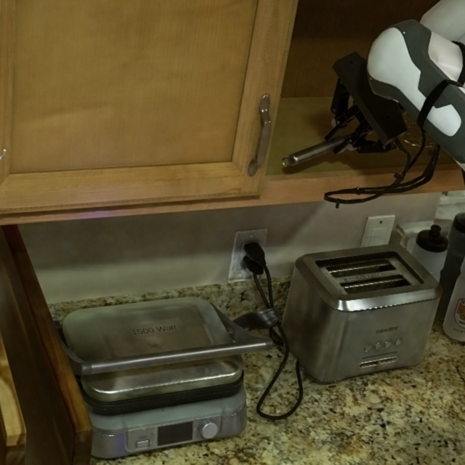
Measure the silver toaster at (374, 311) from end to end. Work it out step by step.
Actual size ≈ 30.8 cm
Endpoints: (281, 322), (437, 304)
Size in pixels = √((437 - 281)² + (322 - 304)²) = 157 px
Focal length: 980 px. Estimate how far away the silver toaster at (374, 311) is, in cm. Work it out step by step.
Distance = focal length × actual size / size in pixels = 980 × 30.8 / 157 = 192.3 cm
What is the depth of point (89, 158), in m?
1.306
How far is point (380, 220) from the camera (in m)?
2.029
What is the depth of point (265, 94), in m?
1.353
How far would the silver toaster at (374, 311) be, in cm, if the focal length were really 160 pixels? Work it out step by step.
Distance = focal length × actual size / size in pixels = 160 × 30.8 / 157 = 31.4 cm
